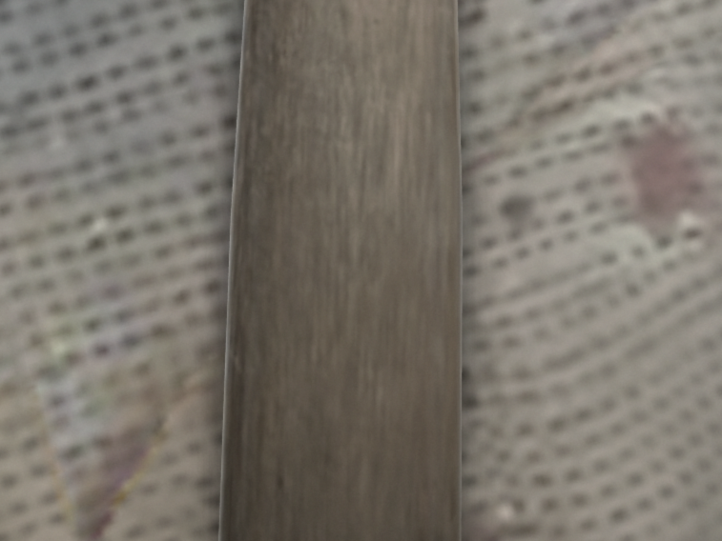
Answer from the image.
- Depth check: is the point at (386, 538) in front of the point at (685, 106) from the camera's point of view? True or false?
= True.
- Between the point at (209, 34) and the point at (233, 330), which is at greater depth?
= point at (209, 34)
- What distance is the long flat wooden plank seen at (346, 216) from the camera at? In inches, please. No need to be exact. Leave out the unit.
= 6
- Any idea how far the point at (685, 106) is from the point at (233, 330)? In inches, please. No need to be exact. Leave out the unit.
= 3
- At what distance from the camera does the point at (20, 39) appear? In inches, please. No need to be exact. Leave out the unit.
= 7
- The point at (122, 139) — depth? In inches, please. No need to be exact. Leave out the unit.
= 7
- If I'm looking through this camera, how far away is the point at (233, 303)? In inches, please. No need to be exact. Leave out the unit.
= 6
